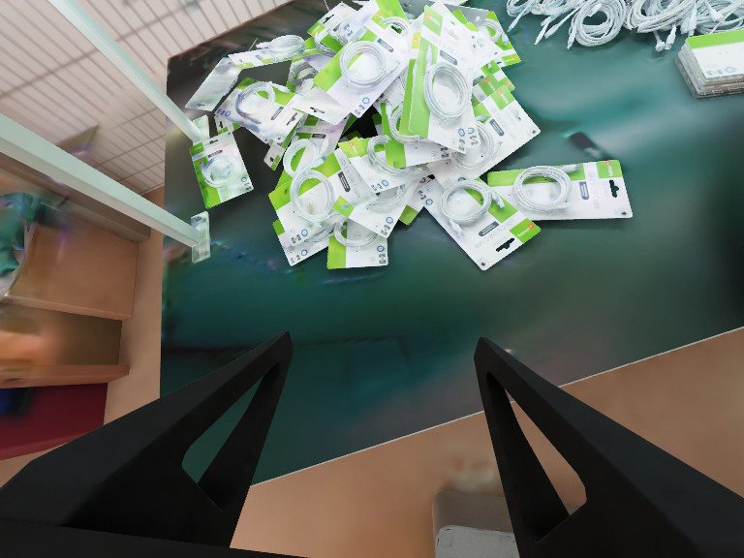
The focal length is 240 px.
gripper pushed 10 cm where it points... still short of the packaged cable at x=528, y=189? Yes.
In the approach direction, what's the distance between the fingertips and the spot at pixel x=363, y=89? 40.8 cm.
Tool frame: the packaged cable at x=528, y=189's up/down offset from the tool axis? Up 1.4 cm.
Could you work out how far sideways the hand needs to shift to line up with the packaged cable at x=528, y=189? Right 21.9 cm.
